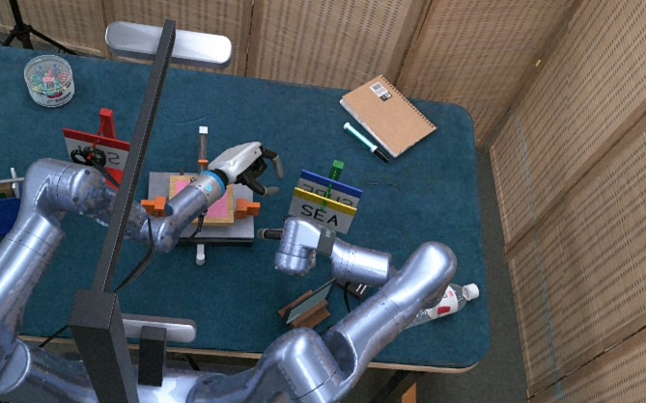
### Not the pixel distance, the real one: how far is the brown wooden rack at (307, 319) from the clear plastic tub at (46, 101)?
2.6 feet.

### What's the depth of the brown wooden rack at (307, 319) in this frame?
5.0 feet.

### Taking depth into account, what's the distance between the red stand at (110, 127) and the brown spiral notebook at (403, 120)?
2.4 feet.

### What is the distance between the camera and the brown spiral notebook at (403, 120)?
6.0 feet.

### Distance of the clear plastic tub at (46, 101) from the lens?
5.5 feet.

